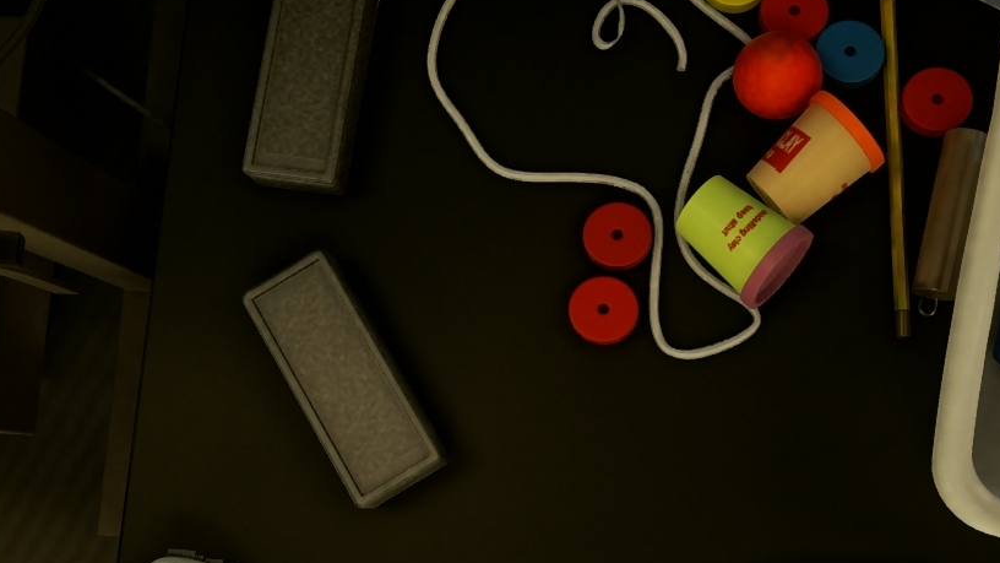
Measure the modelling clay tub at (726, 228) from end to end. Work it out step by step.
Real span: about 4.8 cm
Edge pixels: (691, 196), (763, 256)
Apparent span = sqrt((763 - 691)^2 + (256 - 196)^2) = 94 px
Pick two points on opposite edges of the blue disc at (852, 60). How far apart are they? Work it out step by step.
Real span: about 3.6 cm
Edge pixels: (842, 21), (859, 86)
Apparent span = sqrt((859 - 842)^2 + (86 - 21)^2) = 67 px
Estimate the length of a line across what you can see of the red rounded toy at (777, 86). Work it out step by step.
Real span: about 4.5 cm
Edge pixels: (777, 30), (777, 120)
Apparent span = 120 - 30 = 90 px
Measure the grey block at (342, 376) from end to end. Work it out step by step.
Real span: about 12.8 cm
Edge pixels: (281, 270), (407, 487)
Apparent span = sqrt((407 - 281)^2 + (487 - 270)^2) = 251 px
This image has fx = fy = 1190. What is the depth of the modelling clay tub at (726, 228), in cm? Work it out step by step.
Distance = focal length * real span / apparent span = 1190 * 4.8 / 94 = 60.8 cm
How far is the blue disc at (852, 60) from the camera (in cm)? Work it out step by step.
Distance = focal length * real span / apparent span = 1190 * 3.6 / 67 = 63.9 cm
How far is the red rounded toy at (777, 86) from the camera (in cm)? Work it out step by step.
Distance = focal length * real span / apparent span = 1190 * 4.5 / 90 = 59.5 cm
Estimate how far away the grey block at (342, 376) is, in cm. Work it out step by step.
Distance = focal length * real span / apparent span = 1190 * 12.8 / 251 = 60.7 cm
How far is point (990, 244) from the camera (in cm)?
50.8
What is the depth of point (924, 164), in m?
0.61
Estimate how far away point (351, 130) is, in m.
0.62
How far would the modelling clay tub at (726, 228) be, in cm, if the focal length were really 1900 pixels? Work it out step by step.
Distance = focal length * real span / apparent span = 1900 * 4.8 / 94 = 97.0 cm
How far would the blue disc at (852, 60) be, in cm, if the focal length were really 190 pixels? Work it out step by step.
Distance = focal length * real span / apparent span = 190 * 3.6 / 67 = 10.2 cm
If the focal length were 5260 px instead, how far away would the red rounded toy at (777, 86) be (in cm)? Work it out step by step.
Distance = focal length * real span / apparent span = 5260 * 4.5 / 90 = 263.0 cm
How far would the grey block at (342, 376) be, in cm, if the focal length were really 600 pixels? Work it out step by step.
Distance = focal length * real span / apparent span = 600 * 12.8 / 251 = 30.6 cm
